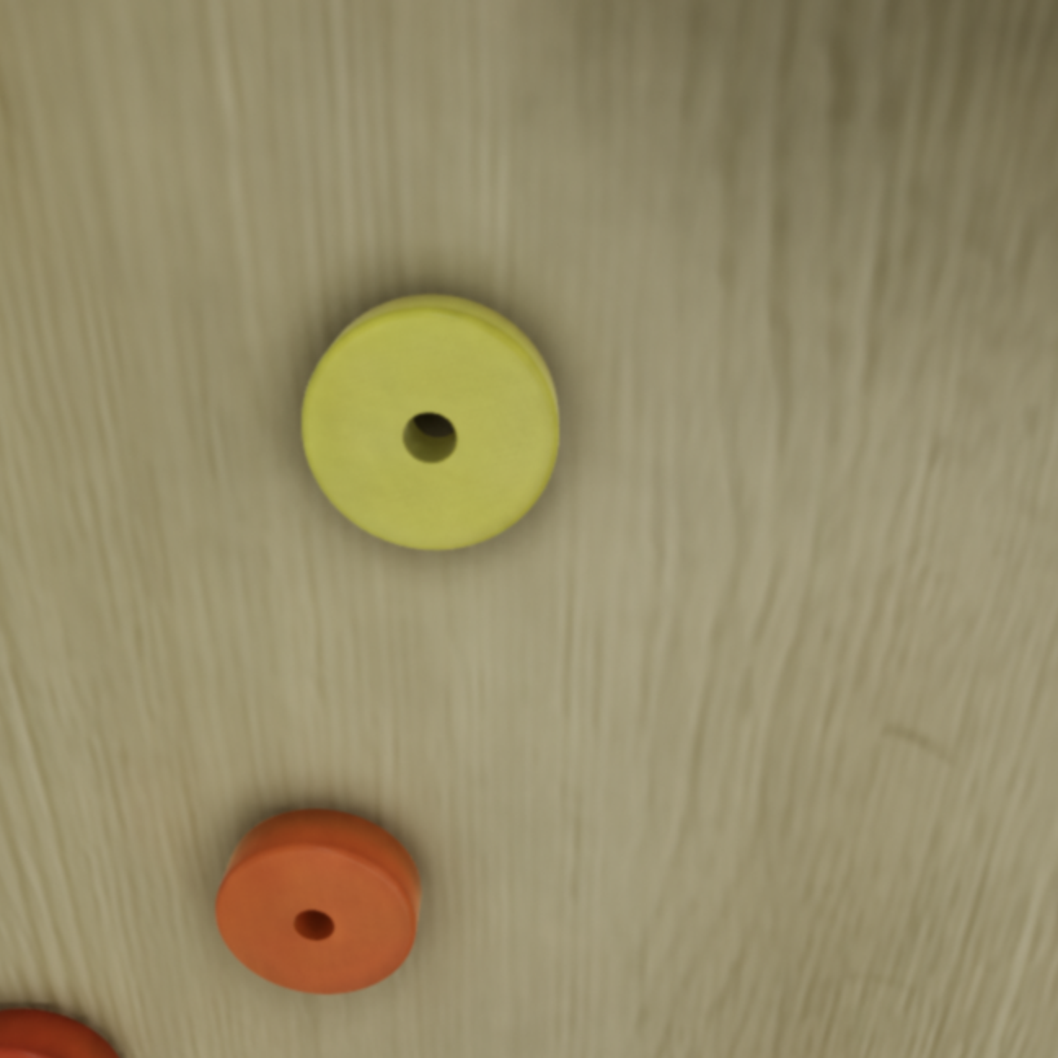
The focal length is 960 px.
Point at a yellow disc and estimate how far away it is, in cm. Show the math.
Pixel: (424, 504)
Opposite edges: (301, 421), (558, 421)
Apparent size = 558 - 301 = 257 px
Actual size ≈ 3.6 cm
Distance from the camera = focal length · actual size / apparent size = 960 · 3.6 / 257 = 13.4 cm
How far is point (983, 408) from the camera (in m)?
0.14
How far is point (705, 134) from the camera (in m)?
0.13
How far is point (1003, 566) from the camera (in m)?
0.15
